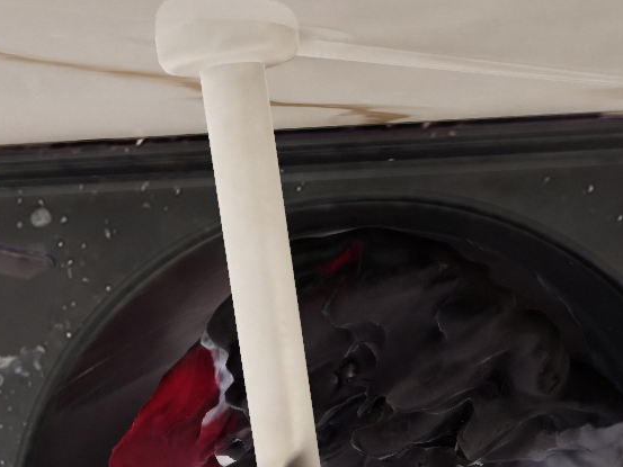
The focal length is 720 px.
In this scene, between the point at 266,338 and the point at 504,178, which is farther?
the point at 504,178

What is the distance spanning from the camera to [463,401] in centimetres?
47.4

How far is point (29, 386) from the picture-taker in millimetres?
456

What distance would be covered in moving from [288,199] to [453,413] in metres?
0.185

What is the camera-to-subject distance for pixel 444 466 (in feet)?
1.642

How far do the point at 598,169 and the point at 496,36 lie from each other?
0.272 m

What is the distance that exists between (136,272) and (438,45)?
0.975ft

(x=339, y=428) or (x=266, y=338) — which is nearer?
(x=266, y=338)

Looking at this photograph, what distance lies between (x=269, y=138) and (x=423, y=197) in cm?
27.5

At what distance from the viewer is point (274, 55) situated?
0.572 feet

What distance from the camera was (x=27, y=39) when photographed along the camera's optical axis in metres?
0.172

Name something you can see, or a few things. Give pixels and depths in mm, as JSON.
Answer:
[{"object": "white tap", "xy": [228, 46], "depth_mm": 164}]

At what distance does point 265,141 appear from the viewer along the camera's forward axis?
0.177 meters

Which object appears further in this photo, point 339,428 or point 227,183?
point 339,428

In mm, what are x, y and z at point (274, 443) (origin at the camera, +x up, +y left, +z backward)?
(-53, 9, -181)

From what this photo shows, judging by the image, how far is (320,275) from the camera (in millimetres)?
494

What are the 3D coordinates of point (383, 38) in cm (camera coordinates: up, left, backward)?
(5.2, -1.9, -19.1)

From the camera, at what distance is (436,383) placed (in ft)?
1.500
